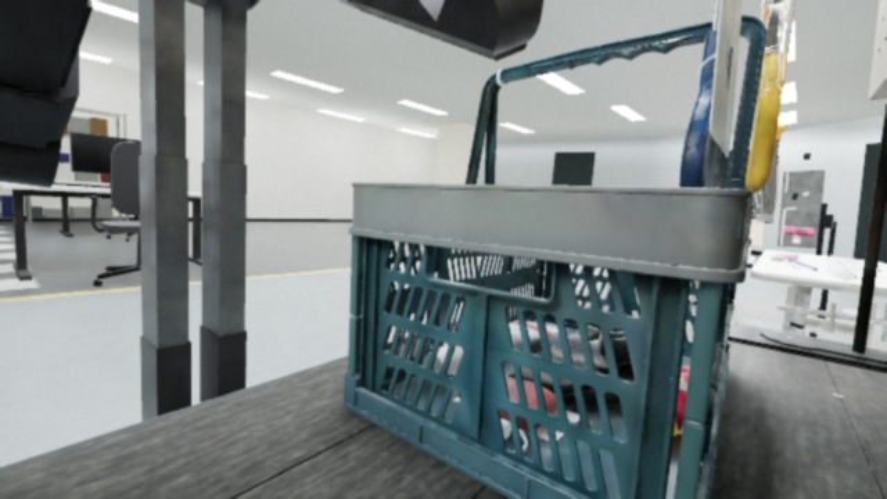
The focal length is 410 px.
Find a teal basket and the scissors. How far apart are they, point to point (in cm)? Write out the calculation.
Teal basket: at (620, 236), depth ~ 15.7 cm
Scissors: at (719, 67), depth ~ 17.3 cm
Gap in the image plane ~ 8.7 cm
Depth gap = 17.3 - 15.7 = 1.6 cm
Straight-line distance = sqrt(gap in the image plane**2 + depth gap**2) = sqrt(8.7**2 + 1.6**2) = 8.8 cm
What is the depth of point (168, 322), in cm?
66.2
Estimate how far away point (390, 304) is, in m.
0.285
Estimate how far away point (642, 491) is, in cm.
16.5
